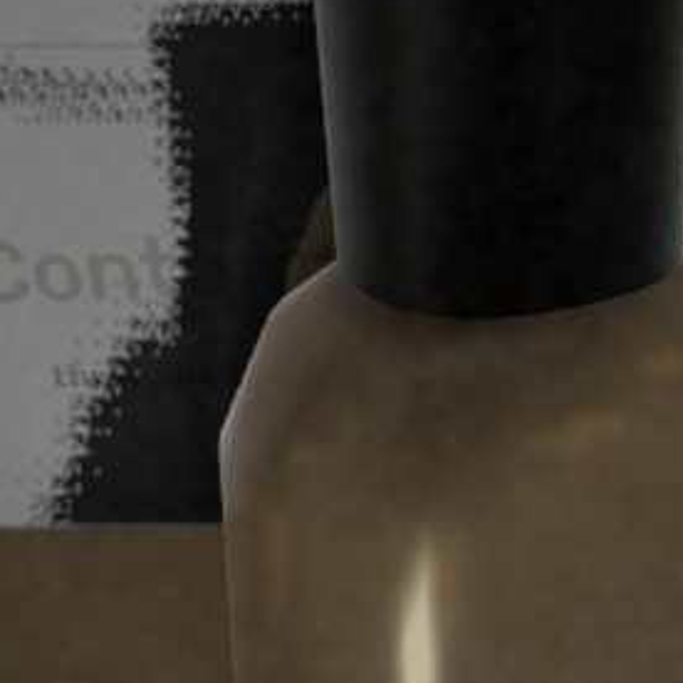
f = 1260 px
which of the spot at column 164, row 167 and the spot at column 454, row 468 does the camera see from farther away
[A] the spot at column 164, row 167
[B] the spot at column 454, row 468
Answer: [A]
What's the depth to the spot at column 342, row 560?
[A] 92 mm
[B] 55 mm
Answer: [A]
Please tell me the depth of the spot at column 73, row 486 as seen from the camera.
[A] 257 mm
[B] 65 mm
[C] 129 mm
Answer: [C]
Estimate how far the beige foundation bottle near column 429, row 642 lies from the spot at column 624, row 612 in the physical scene.
[A] 17 mm
[B] 35 mm
Answer: [A]
